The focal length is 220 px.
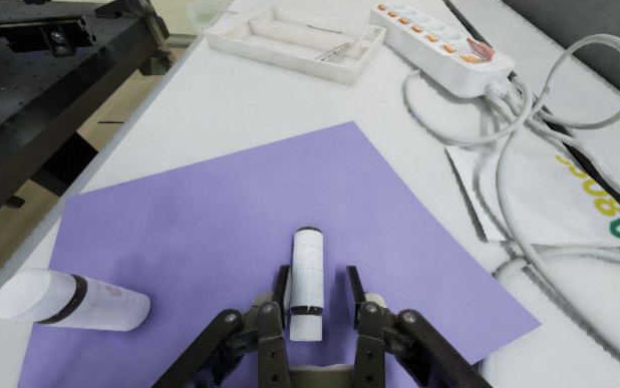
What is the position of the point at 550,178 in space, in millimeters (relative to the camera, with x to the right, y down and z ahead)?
(257, -16, 228)

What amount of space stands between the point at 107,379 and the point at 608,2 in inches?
32.06

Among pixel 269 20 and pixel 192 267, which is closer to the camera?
pixel 192 267

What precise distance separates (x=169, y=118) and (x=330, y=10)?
48.4 cm

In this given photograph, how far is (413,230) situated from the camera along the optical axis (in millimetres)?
201

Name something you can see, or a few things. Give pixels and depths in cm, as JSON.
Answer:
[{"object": "tray", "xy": [267, 43], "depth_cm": 42.2}, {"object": "small bottle", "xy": [307, 302], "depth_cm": 14.5}, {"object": "white cables", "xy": [581, 145], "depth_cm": 24.6}, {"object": "white power strip", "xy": [454, 53], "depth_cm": 30.9}, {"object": "power strip cord", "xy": [619, 42], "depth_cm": 22.7}]

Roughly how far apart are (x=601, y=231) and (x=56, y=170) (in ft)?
2.253

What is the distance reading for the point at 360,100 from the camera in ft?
1.057

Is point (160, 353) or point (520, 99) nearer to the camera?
point (160, 353)

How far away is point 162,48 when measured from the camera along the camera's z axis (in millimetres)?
446

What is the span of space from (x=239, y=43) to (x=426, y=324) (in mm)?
451

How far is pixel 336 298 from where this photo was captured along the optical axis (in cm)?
16.8

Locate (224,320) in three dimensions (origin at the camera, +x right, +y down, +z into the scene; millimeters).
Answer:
(-43, 64, 111)

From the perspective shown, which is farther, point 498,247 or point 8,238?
point 8,238

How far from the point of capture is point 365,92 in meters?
0.334

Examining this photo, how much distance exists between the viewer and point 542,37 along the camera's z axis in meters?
0.455

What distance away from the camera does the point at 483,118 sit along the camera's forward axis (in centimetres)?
29.9

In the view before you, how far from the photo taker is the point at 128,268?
182mm
